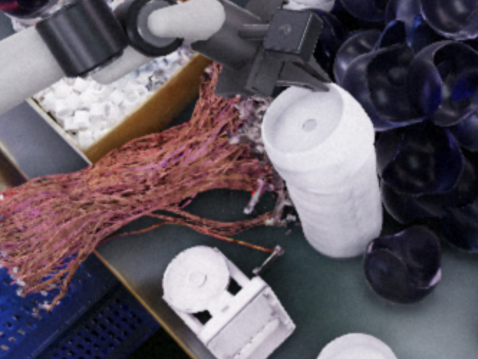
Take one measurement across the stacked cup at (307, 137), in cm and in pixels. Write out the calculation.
Actual size ≈ 10.5 cm
Opposite edges: (268, 157), (363, 110)
Size in pixels = √((363 − 268)² + (157 − 110)²) = 106 px
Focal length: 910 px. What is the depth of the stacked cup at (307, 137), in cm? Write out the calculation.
Distance = focal length × actual size / size in pixels = 910 × 10.5 / 106 = 90.1 cm
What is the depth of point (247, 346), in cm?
115.9
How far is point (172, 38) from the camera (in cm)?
80.6
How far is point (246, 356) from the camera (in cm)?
116.9
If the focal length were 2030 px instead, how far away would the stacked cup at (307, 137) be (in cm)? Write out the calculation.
Distance = focal length × actual size / size in pixels = 2030 × 10.5 / 106 = 201.1 cm
